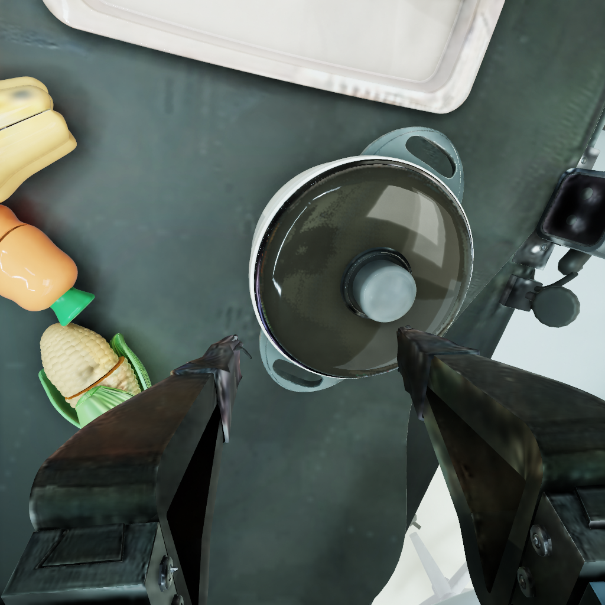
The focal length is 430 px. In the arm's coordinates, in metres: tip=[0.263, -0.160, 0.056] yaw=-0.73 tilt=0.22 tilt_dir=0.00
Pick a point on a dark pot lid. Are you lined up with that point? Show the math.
Dark pot lid: pixel (352, 292)
Spot straight below the gripper: (292, 287)
Error right in the picture ≈ 0.027 m
Error up in the picture ≈ -0.005 m
Picture right, in the arm's axes = (cos(yaw), sin(yaw)) = (cos(-0.73), sin(-0.73)) = (0.745, -0.667)
Picture up, in the arm's axes = (-sin(yaw), cos(yaw)) = (0.667, 0.745)
Move = error right × picture right + error up × picture up = 0.027 × (0.745, -0.667) + (-0.005) × (0.667, 0.745) = (0.017, -0.022) m
Goal = tip + move = (0.263, -0.160) + (0.017, -0.022) = (0.280, -0.182) m
Length of the move = √(0.017² + (-0.022)²) = 0.028 m
Lined up (within 0.02 m)? 0.028 ≥ 0.02, so no
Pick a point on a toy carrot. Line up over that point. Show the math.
Toy carrot: pixel (26, 283)
Spot straight below the gripper: (292, 287)
Error right in the picture ≈ -0.122 m
Error up in the picture ≈ 0.005 m
Picture right, in the arm's axes = (cos(yaw), sin(yaw)) = (cos(-0.73), sin(-0.73)) = (0.745, -0.667)
Picture up, in the arm's axes = (-sin(yaw), cos(yaw)) = (0.667, 0.745)
Move = error right × picture right + error up × picture up = -0.122 × (0.745, -0.667) + 0.005 × (0.667, 0.745) = (-0.088, 0.085) m
Goal = tip + move = (0.263, -0.160) + (-0.088, 0.085) = (0.175, -0.075) m
Length of the move = √((-0.088)² + 0.085²) = 0.122 m
Lined up before the move (within 0.02 m)? 0.122 ≥ 0.02, so no
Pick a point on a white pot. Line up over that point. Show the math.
White pot: pixel (380, 148)
Spot straight below the gripper: (292, 287)
Error right in the picture ≈ 0.048 m
Error up in the picture ≈ 0.057 m
Picture right, in the arm's axes = (cos(yaw), sin(yaw)) = (cos(-0.73), sin(-0.73)) = (0.745, -0.667)
Picture up, in the arm's axes = (-sin(yaw), cos(yaw)) = (0.667, 0.745)
Move = error right × picture right + error up × picture up = 0.048 × (0.745, -0.667) + 0.057 × (0.667, 0.745) = (0.074, 0.010) m
Goal = tip + move = (0.263, -0.160) + (0.074, 0.010) = (0.337, -0.150) m
Length of the move = √(0.074² + 0.010²) = 0.075 m
Lined up before the move (within 0.02 m)? 0.075 ≥ 0.02, so no
